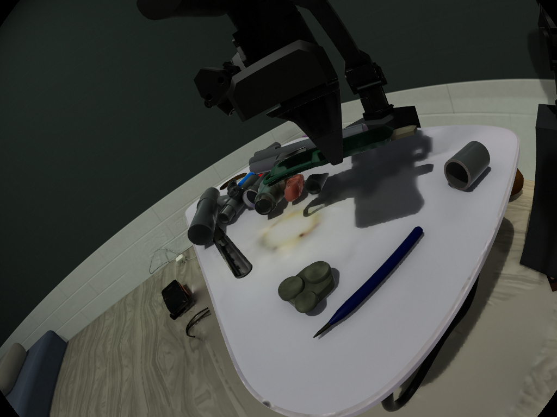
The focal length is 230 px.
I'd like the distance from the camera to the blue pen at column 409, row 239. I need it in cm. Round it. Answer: About 14 centimetres
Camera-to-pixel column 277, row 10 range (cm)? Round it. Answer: About 13 centimetres
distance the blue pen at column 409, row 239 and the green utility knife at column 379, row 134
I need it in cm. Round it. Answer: About 10 centimetres
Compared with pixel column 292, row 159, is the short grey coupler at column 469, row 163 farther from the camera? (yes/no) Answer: No
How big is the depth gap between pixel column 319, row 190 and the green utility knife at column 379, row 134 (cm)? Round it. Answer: About 10 centimetres
